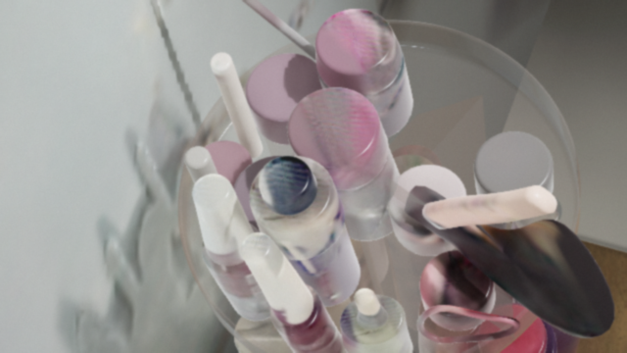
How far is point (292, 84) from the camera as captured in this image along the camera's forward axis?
2.725 feet

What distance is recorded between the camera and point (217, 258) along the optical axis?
74.2 centimetres

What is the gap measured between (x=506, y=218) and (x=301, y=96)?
0.594 feet

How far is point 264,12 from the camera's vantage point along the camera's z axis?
0.812 meters

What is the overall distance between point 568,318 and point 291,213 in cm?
14.6

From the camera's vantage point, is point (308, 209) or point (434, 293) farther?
point (434, 293)

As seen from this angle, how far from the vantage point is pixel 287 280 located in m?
0.704

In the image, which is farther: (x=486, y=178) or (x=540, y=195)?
(x=486, y=178)

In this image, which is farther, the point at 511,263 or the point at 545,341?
the point at 545,341

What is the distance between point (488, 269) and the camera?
74.3 cm

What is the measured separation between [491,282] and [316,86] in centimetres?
15.8

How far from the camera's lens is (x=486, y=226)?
2.432 ft

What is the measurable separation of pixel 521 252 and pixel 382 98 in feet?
0.460

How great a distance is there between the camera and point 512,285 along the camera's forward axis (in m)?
0.732

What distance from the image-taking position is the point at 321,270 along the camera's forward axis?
0.747 m

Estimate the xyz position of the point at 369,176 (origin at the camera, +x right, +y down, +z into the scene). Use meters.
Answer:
(0.030, 0.000, 0.754)

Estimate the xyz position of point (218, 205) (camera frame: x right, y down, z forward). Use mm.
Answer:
(-47, 14, 707)
